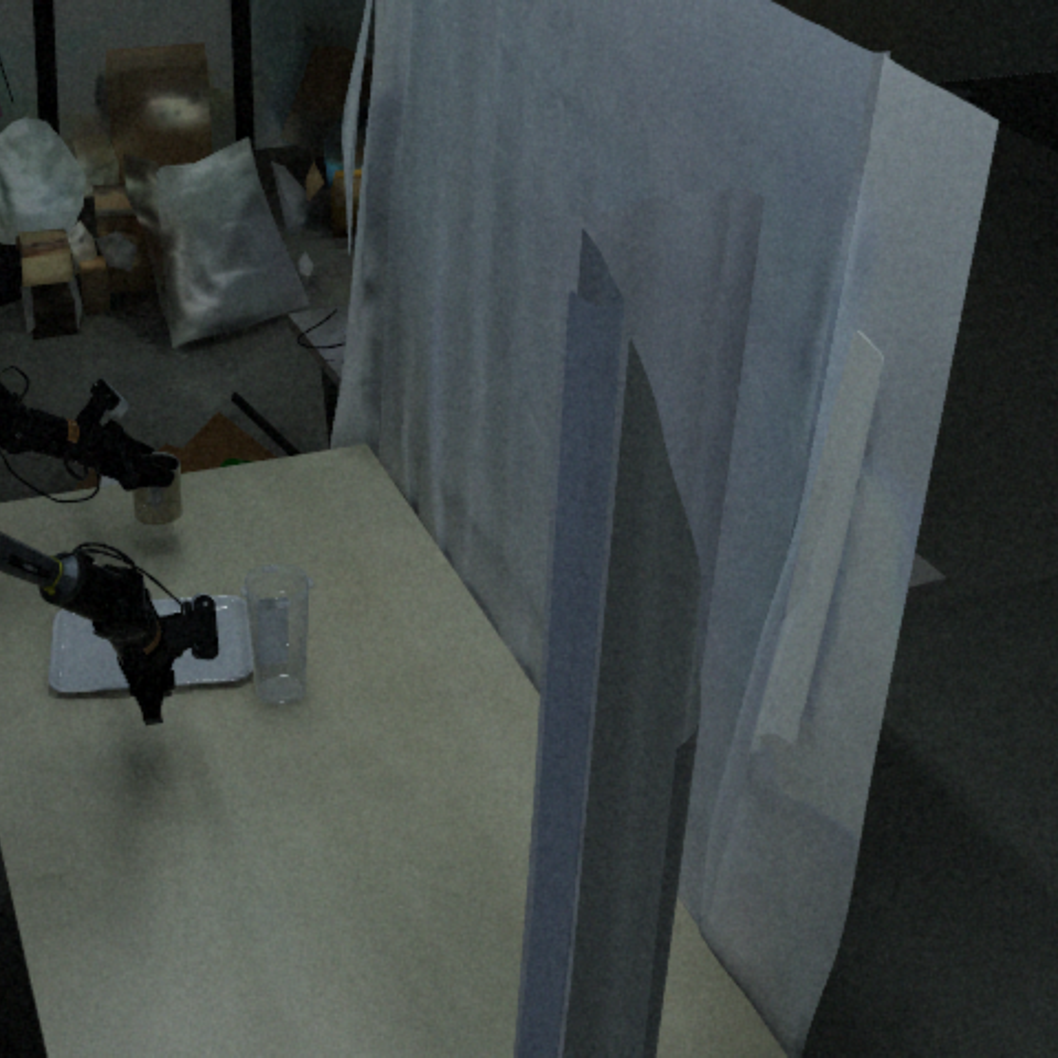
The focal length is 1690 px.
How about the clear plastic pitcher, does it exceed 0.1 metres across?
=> nope
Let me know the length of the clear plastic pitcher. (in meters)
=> Measured along its longest side, the clear plastic pitcher is about 0.18 metres.
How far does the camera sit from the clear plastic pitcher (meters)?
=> The camera is separated from the clear plastic pitcher by 2.09 metres.
